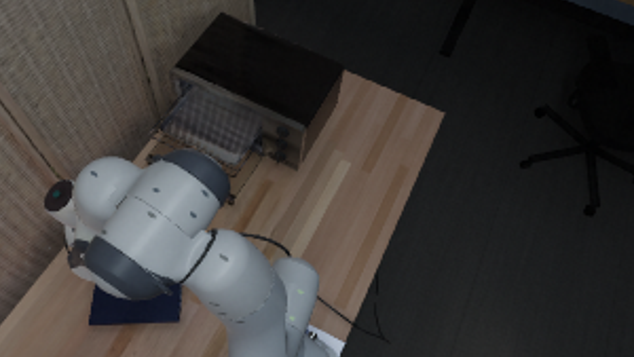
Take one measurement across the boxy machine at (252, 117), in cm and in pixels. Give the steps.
Physical span ≈ 43.3 cm
Endpoints: (169, 75), (311, 147)
Span in pixels = √((311 - 169)² + (147 - 75)²) = 159 px
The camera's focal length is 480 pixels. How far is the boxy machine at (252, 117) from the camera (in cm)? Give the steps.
Depth = focal length · physical span / span in pixels = 480 · 43.3 / 159 = 130.7 cm
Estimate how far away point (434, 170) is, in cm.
239.0
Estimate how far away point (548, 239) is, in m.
2.261
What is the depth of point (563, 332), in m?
2.055
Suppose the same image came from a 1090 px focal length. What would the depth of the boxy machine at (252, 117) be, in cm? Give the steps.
Depth = focal length · physical span / span in pixels = 1090 · 43.3 / 159 = 296.8 cm
